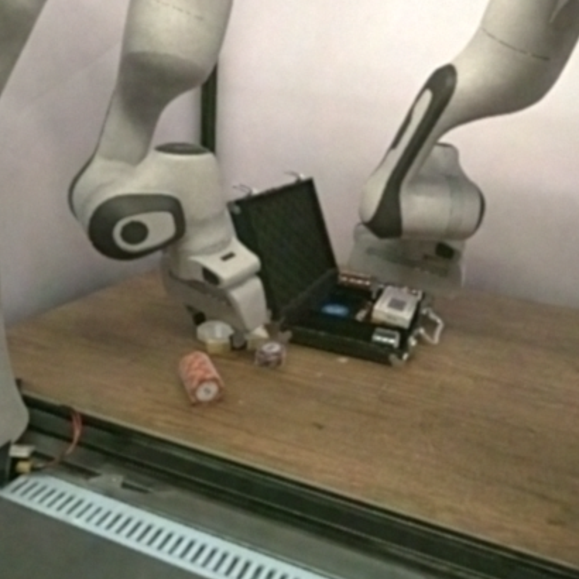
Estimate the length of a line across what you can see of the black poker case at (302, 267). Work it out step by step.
True span ≈ 36.3 cm
Edges: (234, 199), (403, 366)
Apparent span = √((403 − 234)² + (366 − 199)²) = 238 px
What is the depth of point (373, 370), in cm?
76.5
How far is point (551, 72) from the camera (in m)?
0.566
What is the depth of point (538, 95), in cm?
58.8
